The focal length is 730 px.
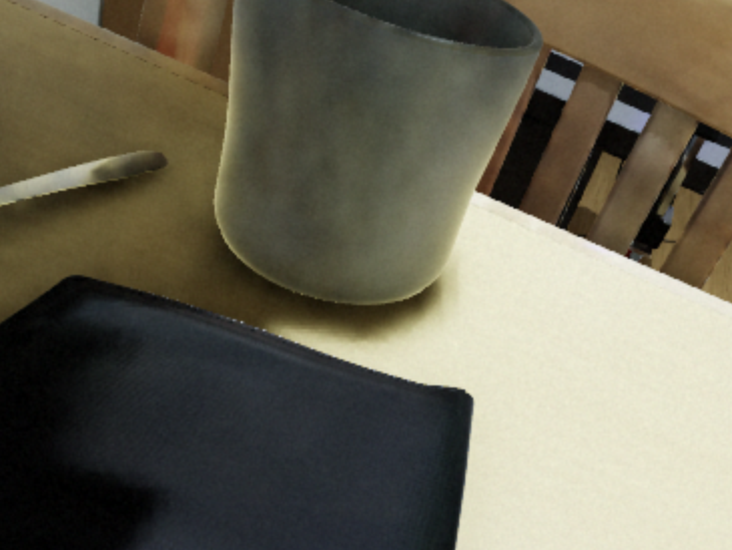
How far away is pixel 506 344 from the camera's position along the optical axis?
234mm

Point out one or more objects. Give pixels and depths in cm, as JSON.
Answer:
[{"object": "grey mug", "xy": [382, 85], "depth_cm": 18.4}]

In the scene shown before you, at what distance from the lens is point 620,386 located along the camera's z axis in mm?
230

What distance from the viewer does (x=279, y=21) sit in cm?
18.7

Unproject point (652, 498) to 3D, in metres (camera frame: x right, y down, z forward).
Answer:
(0.080, 0.062, 0.191)

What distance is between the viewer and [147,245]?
0.761ft

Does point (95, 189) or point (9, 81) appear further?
point (9, 81)

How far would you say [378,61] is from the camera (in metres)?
0.181

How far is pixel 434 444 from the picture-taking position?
163 millimetres

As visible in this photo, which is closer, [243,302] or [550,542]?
[550,542]

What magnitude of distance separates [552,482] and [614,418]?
0.040 metres

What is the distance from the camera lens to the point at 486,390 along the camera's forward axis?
8.38 inches

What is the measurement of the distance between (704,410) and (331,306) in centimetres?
12.9

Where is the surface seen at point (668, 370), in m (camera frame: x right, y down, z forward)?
(0.107, 0.034, 0.244)

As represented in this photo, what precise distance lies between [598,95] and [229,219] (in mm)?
240

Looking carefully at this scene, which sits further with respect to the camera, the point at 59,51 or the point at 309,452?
the point at 59,51

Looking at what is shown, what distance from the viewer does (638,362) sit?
24.4cm

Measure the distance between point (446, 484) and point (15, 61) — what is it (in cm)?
25.2
